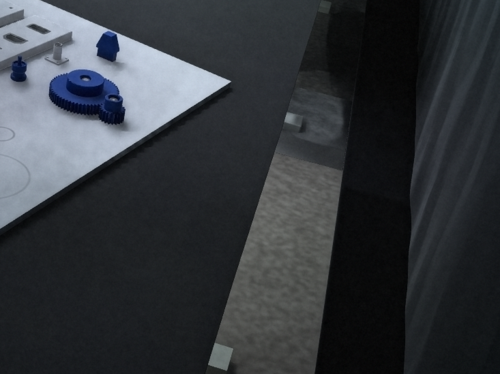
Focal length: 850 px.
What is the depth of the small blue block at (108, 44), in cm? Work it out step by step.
True size ≈ 2.8 cm
Endpoints: (103, 58), (113, 33)
Apparent size = √((113 − 103)² + (58 − 33)²) = 27 px
Depth = focal length × true size / apparent size = 850 × 2.8 / 27 = 88.1 cm
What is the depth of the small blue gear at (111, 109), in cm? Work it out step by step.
True size ≈ 2.6 cm
Endpoints: (110, 123), (114, 94)
Apparent size = √((114 − 110)² + (123 − 94)²) = 29 px
Depth = focal length × true size / apparent size = 850 × 2.6 / 29 = 76.2 cm
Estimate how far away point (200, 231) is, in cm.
63.5
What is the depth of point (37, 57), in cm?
81.8
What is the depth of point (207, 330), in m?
0.547
